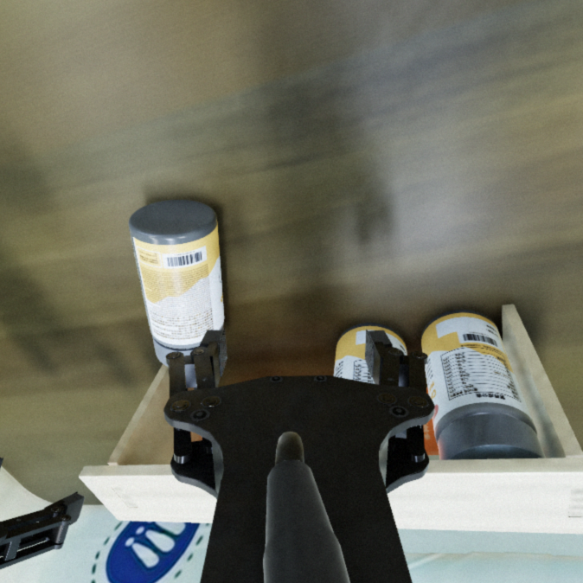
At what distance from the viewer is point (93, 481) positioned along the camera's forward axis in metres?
0.263

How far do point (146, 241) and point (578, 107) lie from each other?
24.0cm

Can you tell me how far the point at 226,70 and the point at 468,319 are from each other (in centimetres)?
21.6

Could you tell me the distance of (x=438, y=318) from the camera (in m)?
0.291

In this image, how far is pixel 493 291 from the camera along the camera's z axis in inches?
10.92

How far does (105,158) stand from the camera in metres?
0.266

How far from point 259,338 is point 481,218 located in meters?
0.186

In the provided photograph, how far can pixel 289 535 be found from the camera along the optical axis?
0.044 metres

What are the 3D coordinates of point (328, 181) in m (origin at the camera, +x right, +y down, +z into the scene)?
(0.023, -0.068, 0.251)

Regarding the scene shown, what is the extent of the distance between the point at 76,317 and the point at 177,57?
0.238m

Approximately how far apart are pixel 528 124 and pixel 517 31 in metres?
0.045

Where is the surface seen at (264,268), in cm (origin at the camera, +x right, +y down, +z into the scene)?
(-2.0, -1.7, 29.6)

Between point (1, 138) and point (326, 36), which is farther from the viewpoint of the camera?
point (1, 138)

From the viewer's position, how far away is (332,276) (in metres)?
0.291

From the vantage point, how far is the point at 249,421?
13.1cm

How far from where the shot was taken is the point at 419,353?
17.9 centimetres

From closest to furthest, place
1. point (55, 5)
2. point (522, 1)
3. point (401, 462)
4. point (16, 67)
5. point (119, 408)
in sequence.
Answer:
point (401, 462) → point (522, 1) → point (55, 5) → point (16, 67) → point (119, 408)

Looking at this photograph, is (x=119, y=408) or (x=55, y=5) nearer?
(x=55, y=5)

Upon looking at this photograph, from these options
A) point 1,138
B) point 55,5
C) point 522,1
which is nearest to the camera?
point 522,1

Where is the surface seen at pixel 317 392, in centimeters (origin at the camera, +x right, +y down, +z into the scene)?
(0.9, 3.5, 14.6)

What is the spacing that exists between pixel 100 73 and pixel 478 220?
0.241 meters

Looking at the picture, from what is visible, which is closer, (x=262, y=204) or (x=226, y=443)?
(x=226, y=443)

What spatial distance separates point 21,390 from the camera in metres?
0.435
